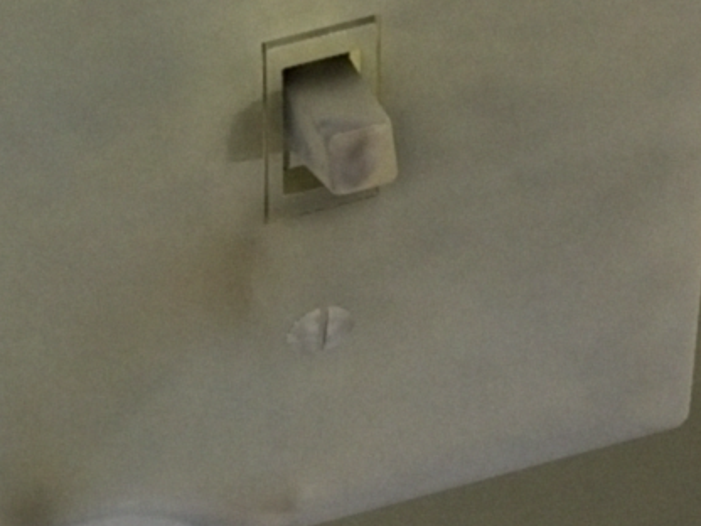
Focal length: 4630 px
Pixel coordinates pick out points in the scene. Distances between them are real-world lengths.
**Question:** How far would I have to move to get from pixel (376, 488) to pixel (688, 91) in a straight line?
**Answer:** 5.7 centimeters

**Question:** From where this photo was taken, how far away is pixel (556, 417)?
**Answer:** 45.7 centimeters

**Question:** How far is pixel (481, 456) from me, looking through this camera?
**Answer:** 45.8 centimeters

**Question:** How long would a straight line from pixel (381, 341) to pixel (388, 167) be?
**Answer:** 4.4 centimeters

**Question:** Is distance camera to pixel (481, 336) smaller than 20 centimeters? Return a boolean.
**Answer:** false

